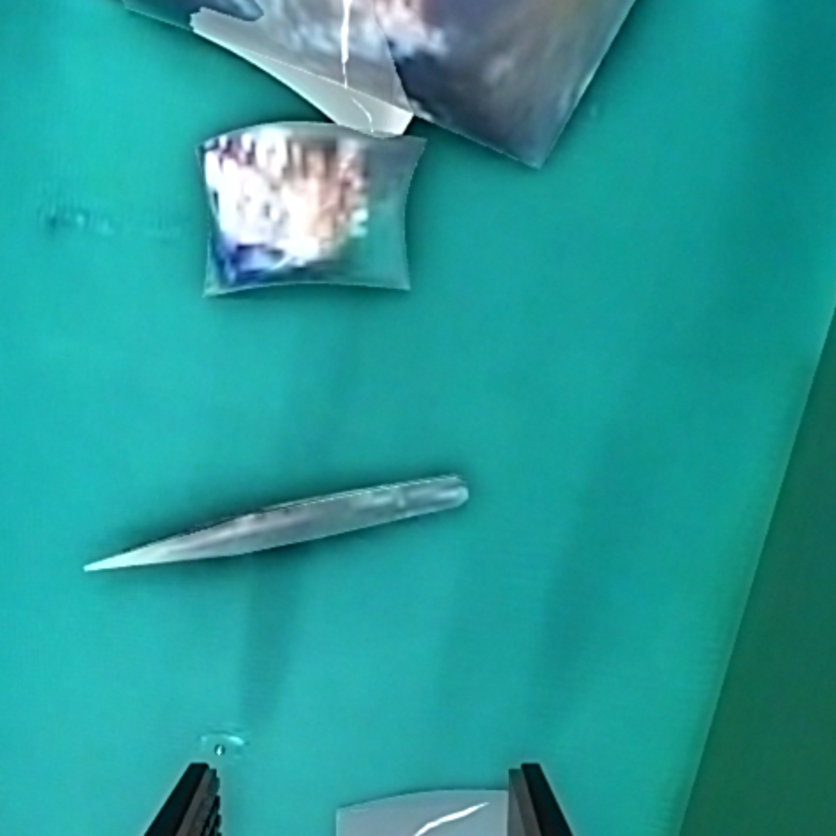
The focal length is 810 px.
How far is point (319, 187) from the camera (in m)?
0.187
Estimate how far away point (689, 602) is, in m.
0.215
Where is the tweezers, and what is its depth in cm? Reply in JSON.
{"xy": [351, 514], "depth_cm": 20.7}
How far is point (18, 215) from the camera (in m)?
0.201
